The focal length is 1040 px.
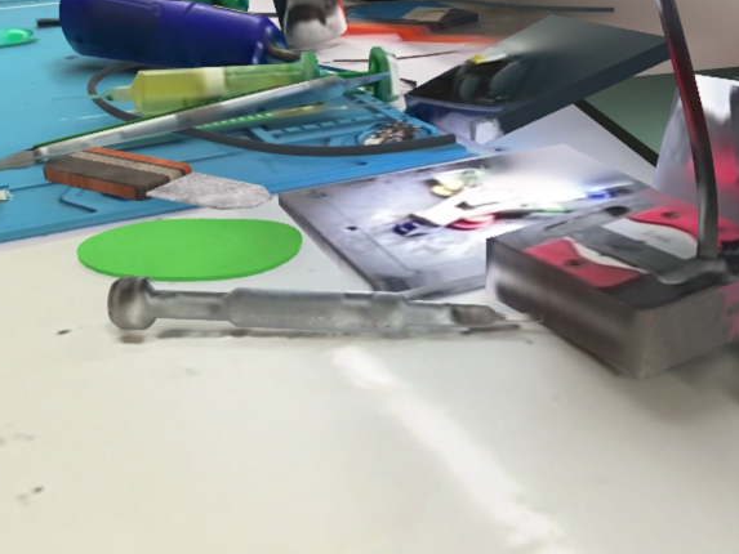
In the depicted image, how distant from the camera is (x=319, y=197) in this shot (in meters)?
0.37

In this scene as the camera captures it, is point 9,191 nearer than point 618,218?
No

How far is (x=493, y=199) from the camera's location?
35.9cm

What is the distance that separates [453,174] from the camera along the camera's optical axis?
0.38m

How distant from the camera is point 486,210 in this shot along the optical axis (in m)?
0.35

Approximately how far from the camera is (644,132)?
418 millimetres

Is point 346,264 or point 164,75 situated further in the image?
point 164,75

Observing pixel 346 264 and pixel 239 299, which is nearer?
pixel 239 299

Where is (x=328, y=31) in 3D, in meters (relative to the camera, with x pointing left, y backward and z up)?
(0.024, -0.611, 0.144)

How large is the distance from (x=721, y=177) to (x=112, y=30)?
0.36m

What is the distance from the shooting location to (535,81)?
1.463ft

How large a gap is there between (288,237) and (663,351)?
134mm

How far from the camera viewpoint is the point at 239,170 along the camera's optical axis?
0.40m

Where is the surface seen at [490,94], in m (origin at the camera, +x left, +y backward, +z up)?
(-0.052, -0.445, 0.078)

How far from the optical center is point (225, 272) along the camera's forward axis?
0.32 meters

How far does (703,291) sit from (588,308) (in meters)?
0.03

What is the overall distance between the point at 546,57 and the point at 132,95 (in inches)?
7.43
